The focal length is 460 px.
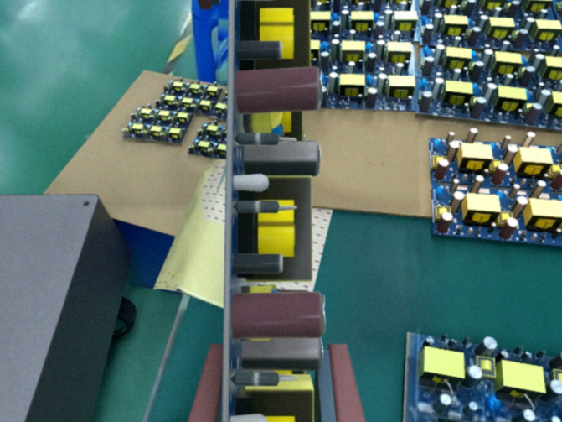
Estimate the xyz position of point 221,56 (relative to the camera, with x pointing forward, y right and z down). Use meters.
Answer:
(1.442, -0.183, -0.474)

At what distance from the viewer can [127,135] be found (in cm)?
100.9

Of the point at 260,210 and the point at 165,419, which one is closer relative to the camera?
the point at 260,210

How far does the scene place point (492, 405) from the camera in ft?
0.820

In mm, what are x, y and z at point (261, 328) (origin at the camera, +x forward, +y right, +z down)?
(80, -3, 20)

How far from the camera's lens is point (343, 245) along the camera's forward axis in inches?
13.00

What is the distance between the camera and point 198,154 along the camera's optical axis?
971 mm

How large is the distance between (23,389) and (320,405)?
674 millimetres

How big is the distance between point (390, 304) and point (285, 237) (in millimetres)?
228

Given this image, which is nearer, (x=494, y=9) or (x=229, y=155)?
(x=229, y=155)

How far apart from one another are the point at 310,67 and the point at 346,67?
0.373 meters

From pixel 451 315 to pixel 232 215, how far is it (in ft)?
0.824

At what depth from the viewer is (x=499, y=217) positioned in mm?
324

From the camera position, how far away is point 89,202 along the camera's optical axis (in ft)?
2.687

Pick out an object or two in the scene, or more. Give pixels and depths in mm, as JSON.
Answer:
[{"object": "circuit board panel", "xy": [271, 346], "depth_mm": 97}]

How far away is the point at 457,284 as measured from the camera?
0.307m

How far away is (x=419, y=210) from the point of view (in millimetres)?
340

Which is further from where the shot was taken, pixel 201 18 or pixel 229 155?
pixel 201 18
